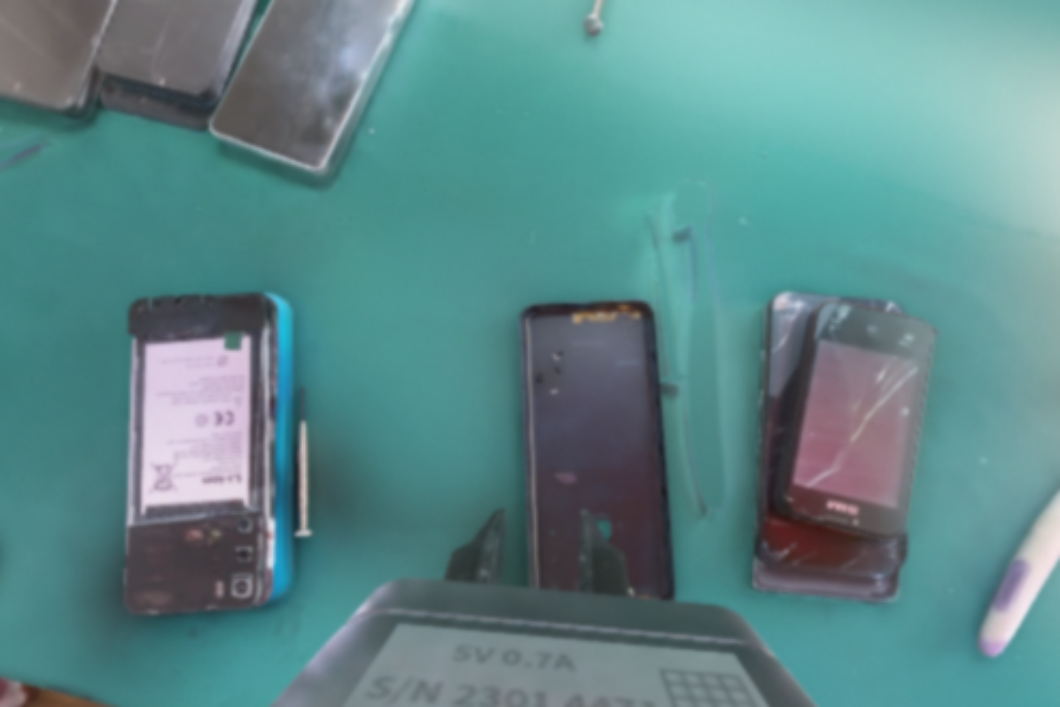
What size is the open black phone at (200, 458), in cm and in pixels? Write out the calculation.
True size ≈ 14.3 cm
Edge pixels: (198, 610), (203, 333)
Size in the image = √((203 − 198)² + (610 − 333)²) = 277 px
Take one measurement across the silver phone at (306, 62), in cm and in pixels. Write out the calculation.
True size ≈ 7.8 cm
Edge pixels: (252, 37), (371, 92)
Size in the image = √((371 − 252)² + (92 − 37)²) = 131 px
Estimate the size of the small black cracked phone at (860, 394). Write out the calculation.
True size ≈ 11.6 cm
Edge pixels: (837, 527), (876, 307)
Size in the image = √((876 − 837)² + (527 − 307)²) = 223 px
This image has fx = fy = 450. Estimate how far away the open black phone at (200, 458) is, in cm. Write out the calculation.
Depth = focal length × true size ÷ size in the image = 450 × 14.3 ÷ 277 = 23.2 cm
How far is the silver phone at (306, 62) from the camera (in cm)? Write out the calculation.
Depth = focal length × true size ÷ size in the image = 450 × 7.8 ÷ 131 = 26.8 cm
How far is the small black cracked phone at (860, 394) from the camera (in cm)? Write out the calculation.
Depth = focal length × true size ÷ size in the image = 450 × 11.6 ÷ 223 = 23.4 cm
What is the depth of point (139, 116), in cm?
27.8
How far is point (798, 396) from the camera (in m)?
0.235
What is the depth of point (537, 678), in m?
0.031
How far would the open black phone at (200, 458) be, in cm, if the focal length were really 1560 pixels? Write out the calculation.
Depth = focal length × true size ÷ size in the image = 1560 × 14.3 ÷ 277 = 80.5 cm
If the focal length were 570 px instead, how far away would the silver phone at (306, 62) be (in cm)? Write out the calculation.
Depth = focal length × true size ÷ size in the image = 570 × 7.8 ÷ 131 = 33.9 cm
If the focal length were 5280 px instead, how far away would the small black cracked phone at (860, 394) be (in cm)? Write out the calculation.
Depth = focal length × true size ÷ size in the image = 5280 × 11.6 ÷ 223 = 274.7 cm
